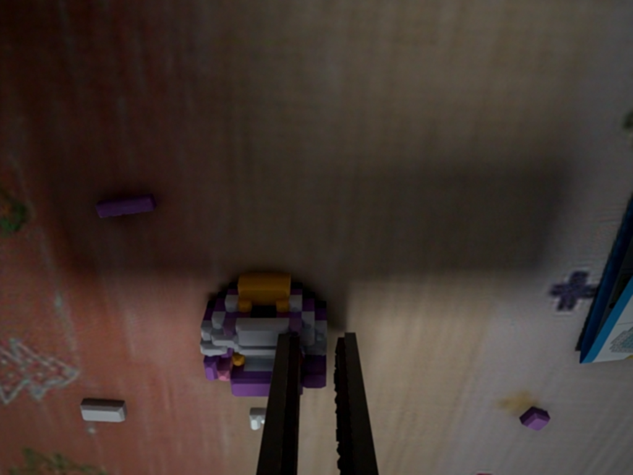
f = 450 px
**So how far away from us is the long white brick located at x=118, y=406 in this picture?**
~7.0 in

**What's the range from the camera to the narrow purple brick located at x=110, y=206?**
~5.1 in

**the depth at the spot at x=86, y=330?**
~6.3 in

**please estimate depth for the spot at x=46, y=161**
~5.0 in

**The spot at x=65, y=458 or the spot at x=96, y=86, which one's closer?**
the spot at x=96, y=86

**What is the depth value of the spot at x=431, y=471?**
~8.2 in

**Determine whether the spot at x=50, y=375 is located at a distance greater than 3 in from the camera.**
yes

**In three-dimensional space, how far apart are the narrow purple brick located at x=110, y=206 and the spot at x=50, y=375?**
~3.4 in

